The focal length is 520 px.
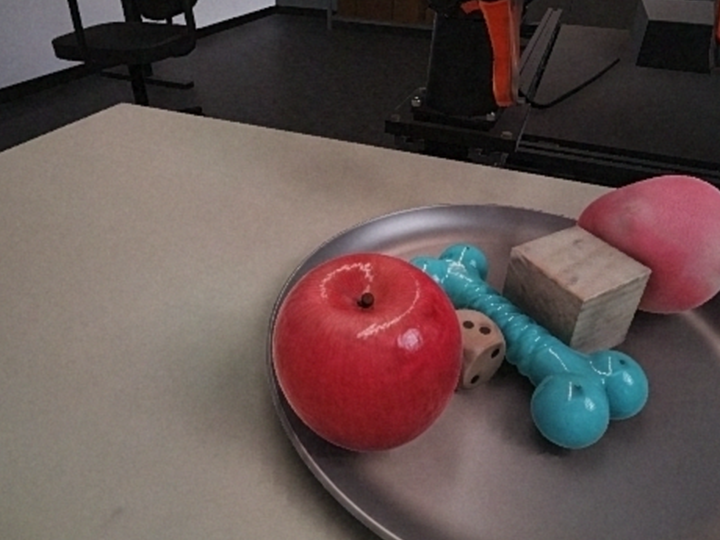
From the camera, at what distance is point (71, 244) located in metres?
0.357

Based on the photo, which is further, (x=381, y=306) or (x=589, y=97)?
(x=589, y=97)

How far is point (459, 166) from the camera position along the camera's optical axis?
1.533ft

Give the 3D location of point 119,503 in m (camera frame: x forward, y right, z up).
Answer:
(0.214, -0.095, -0.092)

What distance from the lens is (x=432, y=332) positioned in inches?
7.63

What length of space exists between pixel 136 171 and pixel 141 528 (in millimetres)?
324

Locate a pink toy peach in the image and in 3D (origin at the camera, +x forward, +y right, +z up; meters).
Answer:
(692,252), at (0.256, 0.164, 0.009)

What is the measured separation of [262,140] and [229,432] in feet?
1.110

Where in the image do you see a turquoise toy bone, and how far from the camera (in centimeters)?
(590, 398), 21.9 centimeters

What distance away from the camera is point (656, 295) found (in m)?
0.270

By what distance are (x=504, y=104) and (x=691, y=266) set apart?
0.135m

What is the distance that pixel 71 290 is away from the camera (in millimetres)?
319

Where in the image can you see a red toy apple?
(362, 313)

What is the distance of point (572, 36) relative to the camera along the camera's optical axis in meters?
0.957

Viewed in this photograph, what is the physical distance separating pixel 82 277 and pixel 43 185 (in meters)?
0.150

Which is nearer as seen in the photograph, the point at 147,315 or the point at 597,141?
the point at 147,315

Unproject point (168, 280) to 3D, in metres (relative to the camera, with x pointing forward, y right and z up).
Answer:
(0.328, -0.120, -0.006)

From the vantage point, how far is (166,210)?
1.301ft

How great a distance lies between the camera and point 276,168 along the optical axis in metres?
0.459

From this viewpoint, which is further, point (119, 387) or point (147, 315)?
point (147, 315)
